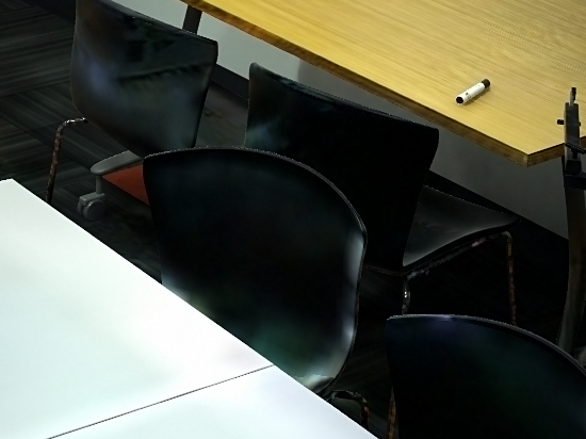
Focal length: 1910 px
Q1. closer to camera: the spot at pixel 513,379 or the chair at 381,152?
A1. the spot at pixel 513,379

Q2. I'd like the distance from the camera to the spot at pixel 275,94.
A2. 3.72 m

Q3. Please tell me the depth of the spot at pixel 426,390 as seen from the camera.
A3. 2.93 m

